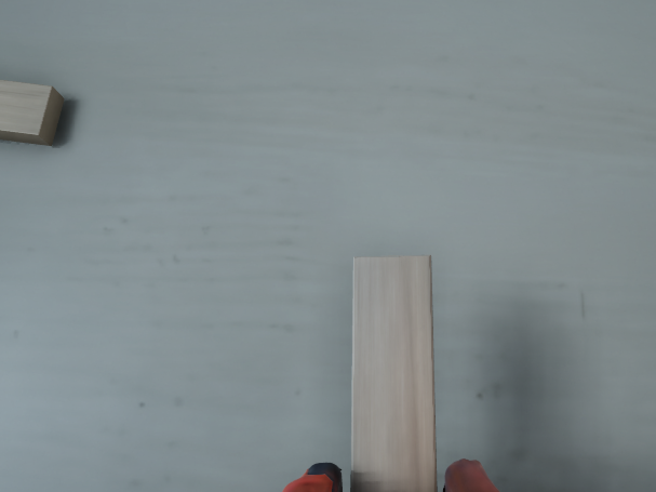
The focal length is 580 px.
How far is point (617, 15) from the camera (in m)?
0.20
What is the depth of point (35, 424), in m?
0.17
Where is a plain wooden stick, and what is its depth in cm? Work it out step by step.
Position in the image: (379, 380)
Edge pixels: (351, 426), (435, 426)
Span in the image = 435 - 351 = 84 px
Actual span ~ 1.7 cm
Depth = focal length * actual span / span in the image = 580 * 1.7 / 84 = 11.7 cm
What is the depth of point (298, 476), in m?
0.16
